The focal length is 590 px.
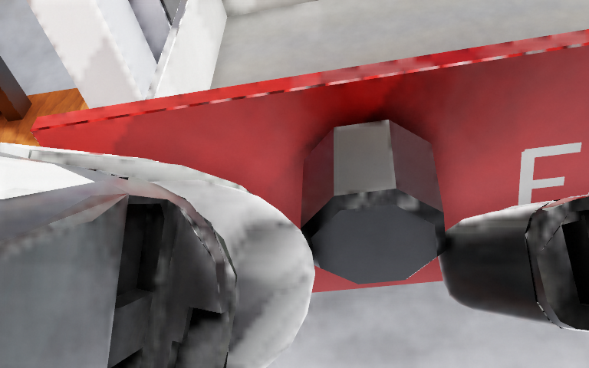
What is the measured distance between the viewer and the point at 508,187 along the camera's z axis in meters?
0.11

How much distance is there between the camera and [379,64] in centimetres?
9.5

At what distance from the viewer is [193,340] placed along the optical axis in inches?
2.57

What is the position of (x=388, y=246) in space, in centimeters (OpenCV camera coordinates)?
(1.4, 0.9, 8.8)

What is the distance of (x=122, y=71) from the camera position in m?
0.18

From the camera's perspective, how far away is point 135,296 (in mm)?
60

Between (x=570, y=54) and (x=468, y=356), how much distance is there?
9.3cm

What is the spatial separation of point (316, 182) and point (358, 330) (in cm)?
8.9

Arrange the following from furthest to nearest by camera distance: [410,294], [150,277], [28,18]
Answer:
[28,18], [410,294], [150,277]

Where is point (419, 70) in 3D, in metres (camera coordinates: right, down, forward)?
(0.020, -0.018, 0.092)

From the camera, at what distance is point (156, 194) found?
6.2cm

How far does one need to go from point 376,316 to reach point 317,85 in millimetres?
94

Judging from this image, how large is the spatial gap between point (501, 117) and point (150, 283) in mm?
64

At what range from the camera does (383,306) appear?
17.1 cm

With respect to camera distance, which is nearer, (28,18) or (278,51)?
(278,51)

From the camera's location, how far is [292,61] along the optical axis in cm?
20.0

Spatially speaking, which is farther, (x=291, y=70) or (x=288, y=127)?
(x=291, y=70)

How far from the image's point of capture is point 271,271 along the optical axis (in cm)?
7.1

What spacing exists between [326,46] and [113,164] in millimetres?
148

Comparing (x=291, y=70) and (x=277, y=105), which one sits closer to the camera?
(x=277, y=105)

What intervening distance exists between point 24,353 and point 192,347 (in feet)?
0.12

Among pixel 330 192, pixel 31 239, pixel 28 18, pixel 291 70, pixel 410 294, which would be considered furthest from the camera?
pixel 28 18

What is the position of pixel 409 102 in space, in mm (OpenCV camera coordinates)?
(19, -13, 96)
